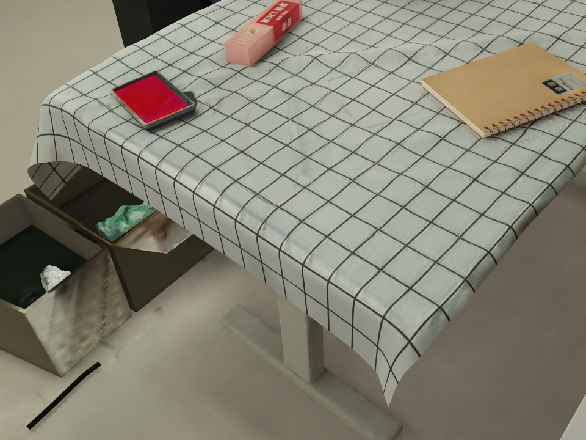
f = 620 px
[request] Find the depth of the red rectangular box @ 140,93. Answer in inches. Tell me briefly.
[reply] Its depth is about 36.7 inches.
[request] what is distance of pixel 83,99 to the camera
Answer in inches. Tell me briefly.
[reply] I'd estimate 37.1 inches.
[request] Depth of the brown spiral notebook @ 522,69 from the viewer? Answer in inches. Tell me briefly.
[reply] Roughly 36.5 inches from the viewpoint.
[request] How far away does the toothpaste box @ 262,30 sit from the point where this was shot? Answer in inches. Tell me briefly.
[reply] It's roughly 39.8 inches from the lens.
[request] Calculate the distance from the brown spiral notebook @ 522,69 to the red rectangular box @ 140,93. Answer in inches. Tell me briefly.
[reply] Best guess: 22.6 inches.
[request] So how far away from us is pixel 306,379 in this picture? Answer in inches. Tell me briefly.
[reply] Maybe 53.6 inches.
